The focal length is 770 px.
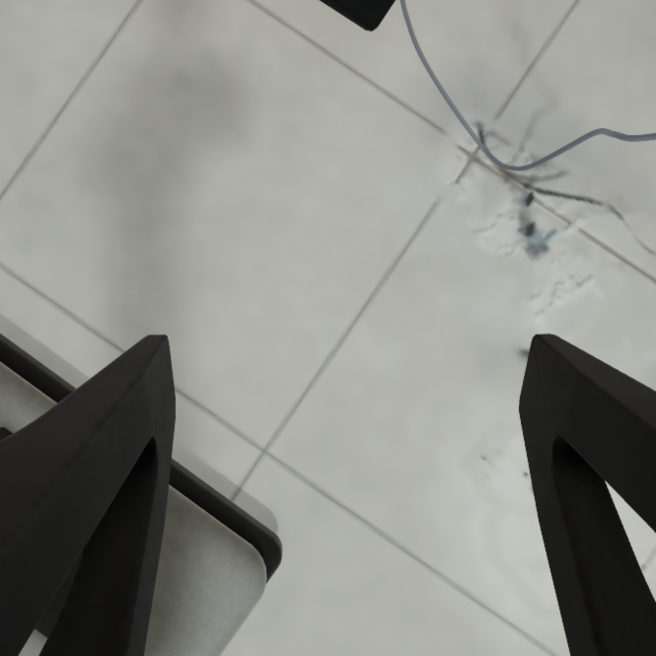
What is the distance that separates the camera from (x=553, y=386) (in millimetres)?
100

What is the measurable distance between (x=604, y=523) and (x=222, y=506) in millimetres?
864

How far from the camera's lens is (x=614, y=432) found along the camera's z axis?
0.083m

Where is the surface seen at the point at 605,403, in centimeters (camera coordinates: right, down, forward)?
(3.0, 0.8, 8.5)

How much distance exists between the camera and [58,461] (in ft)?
0.218

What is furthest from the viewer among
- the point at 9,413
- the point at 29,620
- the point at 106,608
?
the point at 9,413

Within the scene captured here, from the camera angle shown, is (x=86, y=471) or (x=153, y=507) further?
(x=153, y=507)

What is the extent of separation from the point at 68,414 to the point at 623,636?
0.066m

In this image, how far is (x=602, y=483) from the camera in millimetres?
100

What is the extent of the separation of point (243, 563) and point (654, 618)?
31.21 inches

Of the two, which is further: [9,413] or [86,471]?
[9,413]

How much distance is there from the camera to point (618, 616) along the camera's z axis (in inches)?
3.62

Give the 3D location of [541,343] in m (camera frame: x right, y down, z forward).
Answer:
(0.029, 0.002, 0.105)

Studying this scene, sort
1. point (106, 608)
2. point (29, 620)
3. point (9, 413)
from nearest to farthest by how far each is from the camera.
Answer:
point (29, 620), point (106, 608), point (9, 413)

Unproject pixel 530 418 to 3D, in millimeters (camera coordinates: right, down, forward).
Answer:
(28, 13, 111)

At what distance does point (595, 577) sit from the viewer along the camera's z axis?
9.4 centimetres

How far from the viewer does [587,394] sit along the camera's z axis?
0.089 metres

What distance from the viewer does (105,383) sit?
0.086 m

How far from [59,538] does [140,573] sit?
1.22 inches

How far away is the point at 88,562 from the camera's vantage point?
3.65 inches

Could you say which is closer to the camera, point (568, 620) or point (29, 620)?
point (29, 620)

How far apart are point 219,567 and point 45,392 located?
29.2cm

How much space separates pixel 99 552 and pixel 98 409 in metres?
0.025
